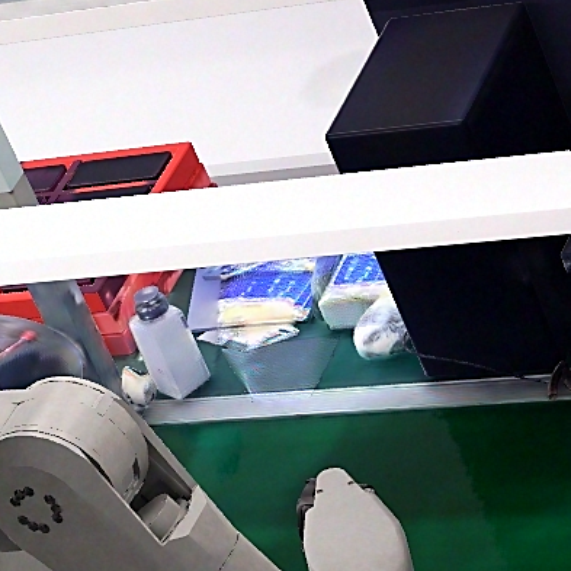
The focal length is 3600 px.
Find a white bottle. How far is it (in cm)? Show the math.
Position in the image: (180, 374)
Endpoints: (144, 363), (194, 340)
Apparent size = √((194 − 144)² + (363 − 340)²) = 55 px
True size ≈ 6.7 cm
Depth = focal length × true size / apparent size = 3600 × 6.7 / 55 = 438.5 cm
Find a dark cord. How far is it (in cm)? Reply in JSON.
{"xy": [563, 365], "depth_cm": 392.9}
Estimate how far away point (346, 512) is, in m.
3.272
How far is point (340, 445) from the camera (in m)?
3.997
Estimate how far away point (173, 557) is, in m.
2.822
